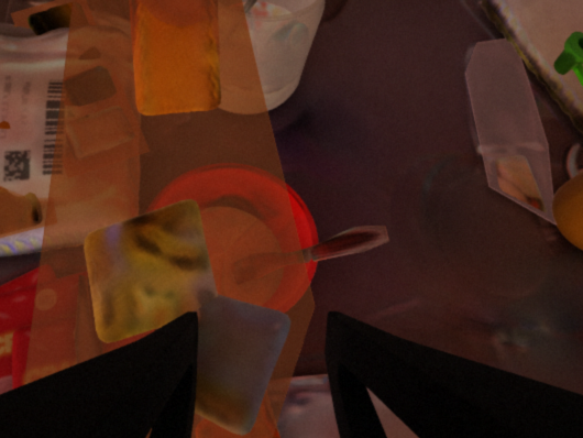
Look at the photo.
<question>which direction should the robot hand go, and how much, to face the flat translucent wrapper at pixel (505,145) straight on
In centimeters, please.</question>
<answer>Pointing the fingers straight at the flat translucent wrapper at pixel (505,145) calls for a shift of 20.7 cm right and 1.4 cm up.</answer>
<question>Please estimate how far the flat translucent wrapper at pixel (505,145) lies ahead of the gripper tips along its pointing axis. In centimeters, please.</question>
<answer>The approach depth from the fingertips to the flat translucent wrapper at pixel (505,145) is about 24.1 cm.</answer>
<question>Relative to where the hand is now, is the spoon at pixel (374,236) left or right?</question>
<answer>The lateral correction needed for the spoon at pixel (374,236) is to the right.</answer>
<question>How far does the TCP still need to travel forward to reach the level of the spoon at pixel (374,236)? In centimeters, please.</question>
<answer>The forward distance from the fingertips along the approach axis to the spoon at pixel (374,236) is 11.3 cm.</answer>
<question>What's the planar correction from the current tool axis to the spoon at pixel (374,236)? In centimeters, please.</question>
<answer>The in-plane displacement from the gripper axis to the spoon at pixel (374,236) amounts to 6.6 cm right and 1.4 cm down.</answer>
